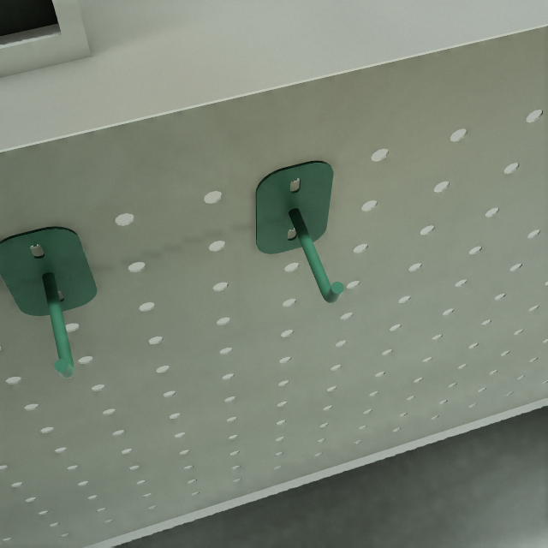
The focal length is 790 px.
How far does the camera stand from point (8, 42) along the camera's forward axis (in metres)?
0.685

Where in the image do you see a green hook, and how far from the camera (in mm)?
(271, 199), 236 mm

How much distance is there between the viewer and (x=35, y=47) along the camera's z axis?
0.692 meters

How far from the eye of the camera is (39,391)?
11.61 inches

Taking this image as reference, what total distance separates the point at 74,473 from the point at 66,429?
5.6 cm

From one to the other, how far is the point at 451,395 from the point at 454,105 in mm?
273

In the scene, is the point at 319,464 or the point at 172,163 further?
the point at 319,464

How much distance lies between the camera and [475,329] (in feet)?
1.268

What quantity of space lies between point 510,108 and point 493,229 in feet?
0.241

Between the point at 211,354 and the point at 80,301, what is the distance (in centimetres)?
7.8

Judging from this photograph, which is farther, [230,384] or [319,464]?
[319,464]

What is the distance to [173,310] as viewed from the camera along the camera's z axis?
0.275 m

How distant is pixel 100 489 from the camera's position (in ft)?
1.339

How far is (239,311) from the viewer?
29.2 cm

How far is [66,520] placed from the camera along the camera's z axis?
0.433 m

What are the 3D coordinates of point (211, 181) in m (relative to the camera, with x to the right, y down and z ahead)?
(-0.017, -0.026, 0.221)

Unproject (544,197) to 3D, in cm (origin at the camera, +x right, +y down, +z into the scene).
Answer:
(10.0, -2.8, 29.3)
